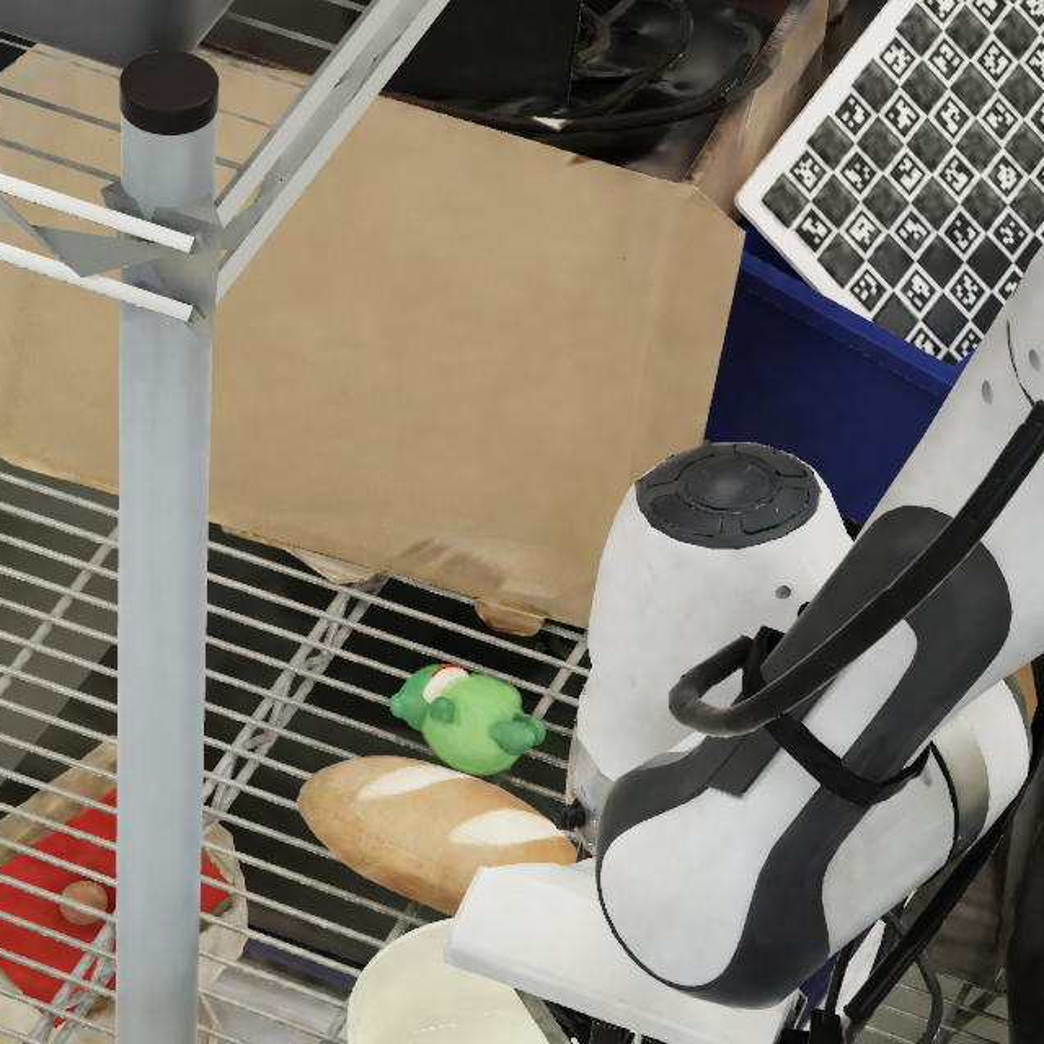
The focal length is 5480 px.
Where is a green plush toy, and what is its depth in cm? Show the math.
Location: (480, 720)
Opposite edges: (421, 668), (515, 760)
Apparent size = √((515 − 421)² + (760 − 668)²) = 132 px
True size ≈ 6.2 cm
Distance = focal length × true size / apparent size = 5480 × 6.2 / 132 = 257.4 cm
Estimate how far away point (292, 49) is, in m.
2.54
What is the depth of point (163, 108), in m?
1.44
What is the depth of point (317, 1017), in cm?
293.5
